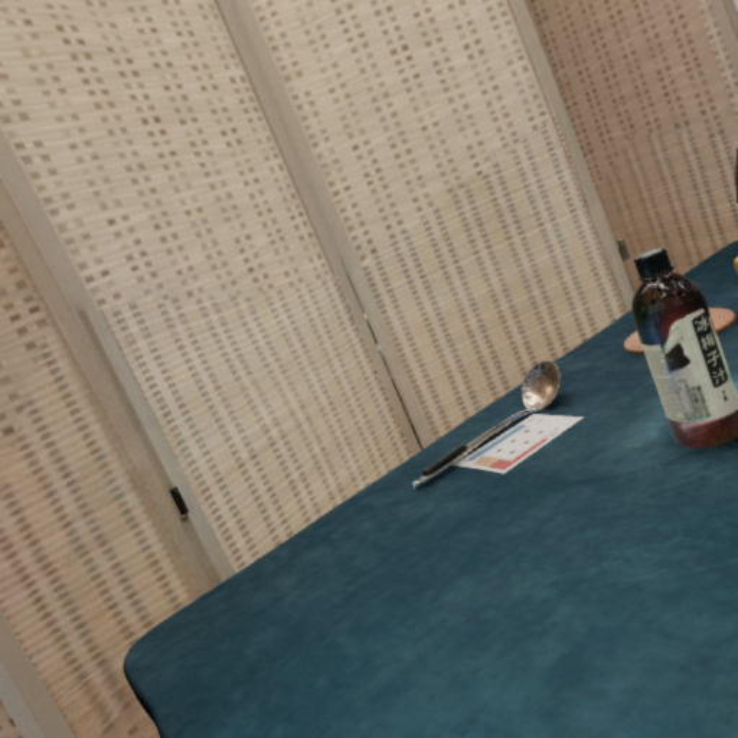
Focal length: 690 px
Depth-wise, of the spot at (81, 567) and the silver ladle located at (547, 375), the nearer is the spot at (81, 567).
The z-distance from the camera to the white printed card located at (496, 454) is 33.8 in.
The depth offset of the spot at (424, 532) relative to the dark brown bottle located at (707, 378) is 3.9 in.
Weighing the spot at (110, 294) against the spot at (420, 655) for camera distance, the nearer is the spot at (420, 655).
